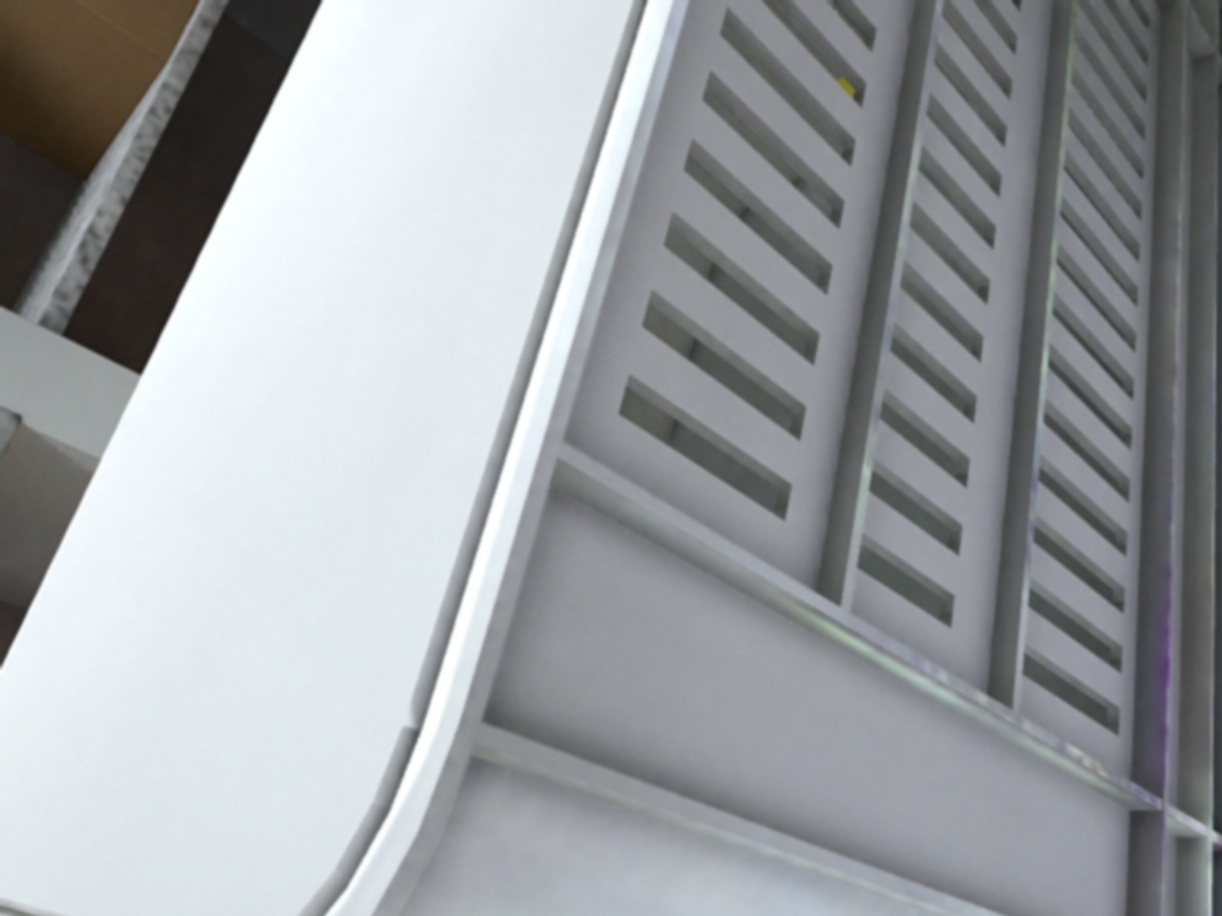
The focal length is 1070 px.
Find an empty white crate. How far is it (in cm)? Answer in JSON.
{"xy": [860, 883], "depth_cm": 22.2}
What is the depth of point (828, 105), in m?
0.270
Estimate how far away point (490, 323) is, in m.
0.210
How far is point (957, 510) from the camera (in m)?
0.283
